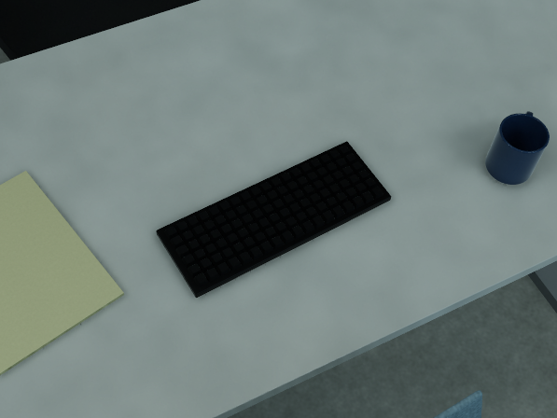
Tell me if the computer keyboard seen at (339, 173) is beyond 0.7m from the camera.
Yes
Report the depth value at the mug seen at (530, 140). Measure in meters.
1.42
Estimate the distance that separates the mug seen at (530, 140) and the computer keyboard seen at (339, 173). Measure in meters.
0.32
